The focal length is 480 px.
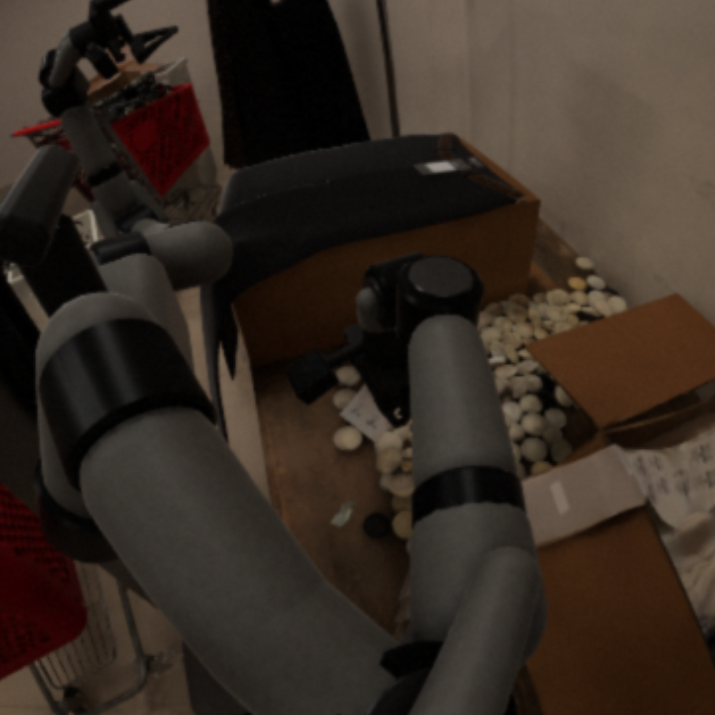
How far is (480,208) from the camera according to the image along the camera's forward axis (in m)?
0.774

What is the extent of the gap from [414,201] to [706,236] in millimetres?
537

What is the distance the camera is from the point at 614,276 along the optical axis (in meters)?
0.987

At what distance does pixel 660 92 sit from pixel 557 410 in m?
0.614

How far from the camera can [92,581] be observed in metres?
1.277

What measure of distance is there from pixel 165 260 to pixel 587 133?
0.925m

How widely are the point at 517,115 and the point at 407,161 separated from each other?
48.4cm

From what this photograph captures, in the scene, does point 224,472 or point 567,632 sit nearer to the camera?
point 224,472

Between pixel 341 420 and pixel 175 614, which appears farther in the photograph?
pixel 341 420

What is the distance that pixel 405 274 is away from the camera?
34.6 centimetres

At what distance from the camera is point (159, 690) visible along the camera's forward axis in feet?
3.420

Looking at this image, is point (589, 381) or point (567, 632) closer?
point (567, 632)

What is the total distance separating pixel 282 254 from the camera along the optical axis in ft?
2.371

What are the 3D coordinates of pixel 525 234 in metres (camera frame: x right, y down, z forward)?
(0.324, -0.233, 0.864)

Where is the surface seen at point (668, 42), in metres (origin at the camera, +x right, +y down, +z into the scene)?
(0.566, -0.545, 0.600)

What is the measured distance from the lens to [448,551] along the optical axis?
0.690 feet

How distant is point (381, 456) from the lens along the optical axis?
2.303 ft
